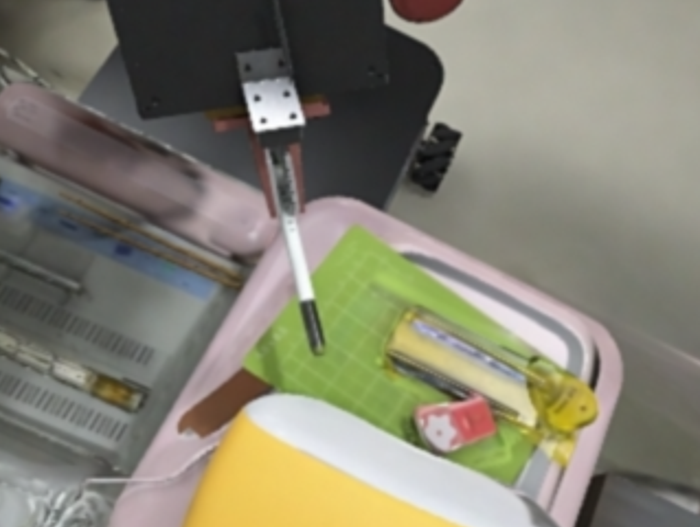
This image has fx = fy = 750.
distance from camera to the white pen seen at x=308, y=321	19 inches.
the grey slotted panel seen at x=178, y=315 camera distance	33 inches.
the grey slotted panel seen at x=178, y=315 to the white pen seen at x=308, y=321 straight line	15 inches.
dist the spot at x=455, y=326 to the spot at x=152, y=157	19 inches.
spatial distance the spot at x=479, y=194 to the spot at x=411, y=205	7 inches.
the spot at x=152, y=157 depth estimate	35 inches.
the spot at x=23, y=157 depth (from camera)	35 inches.
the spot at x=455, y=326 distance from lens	22 inches.
